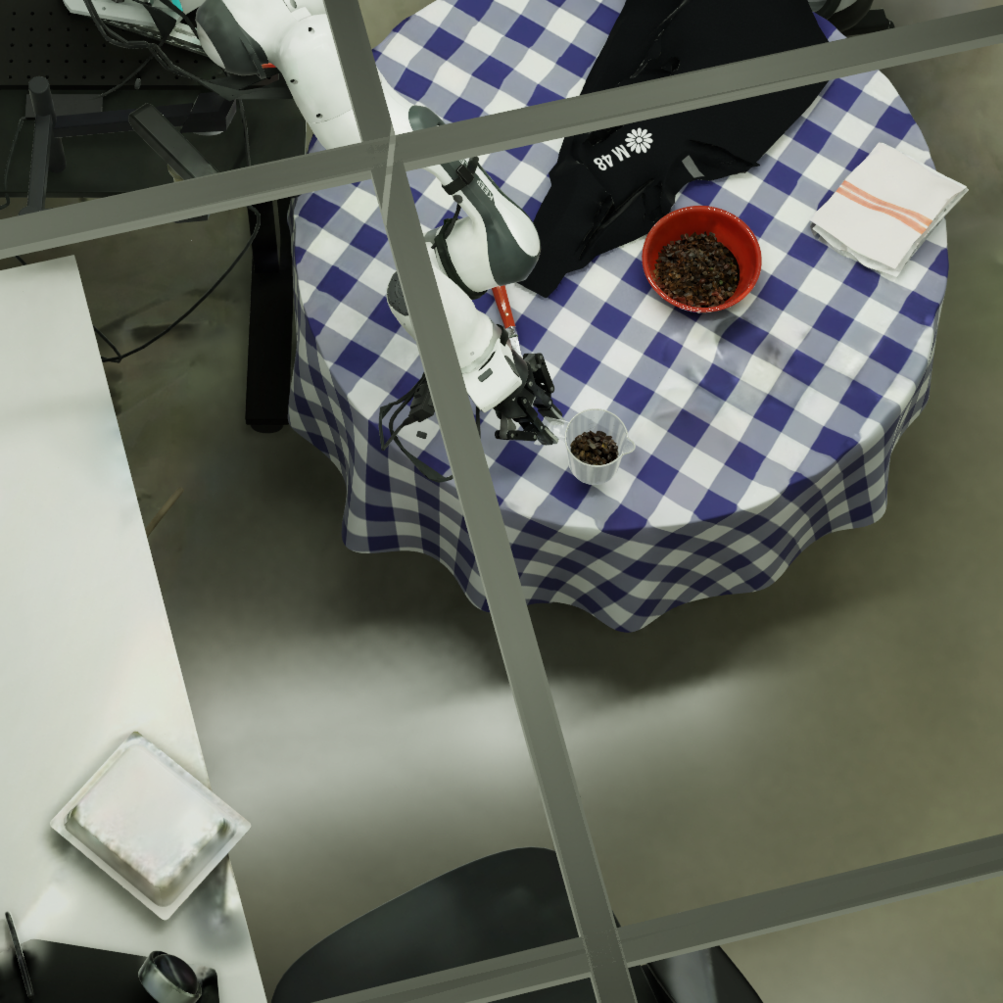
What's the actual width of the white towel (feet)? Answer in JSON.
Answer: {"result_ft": 0.5}
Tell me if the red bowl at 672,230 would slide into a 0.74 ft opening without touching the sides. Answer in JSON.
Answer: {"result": true}
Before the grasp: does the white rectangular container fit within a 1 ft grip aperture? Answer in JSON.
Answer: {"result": true}
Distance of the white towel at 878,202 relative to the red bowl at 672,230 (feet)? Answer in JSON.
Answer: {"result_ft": 1.0}
